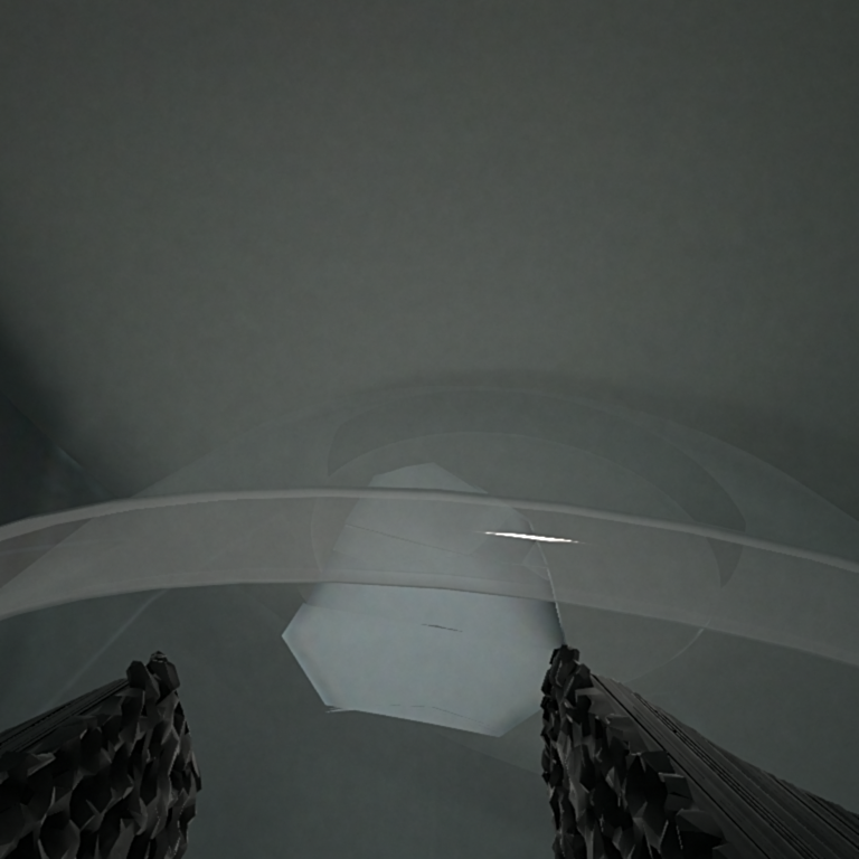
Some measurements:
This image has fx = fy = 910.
planar end effector move to the point at (389, 593): 0.001m right; 0.005m up
the point at (291, 632) lateral side relative to the gripper: left
fingertip approach offset of the point at (403, 653): 0.017m
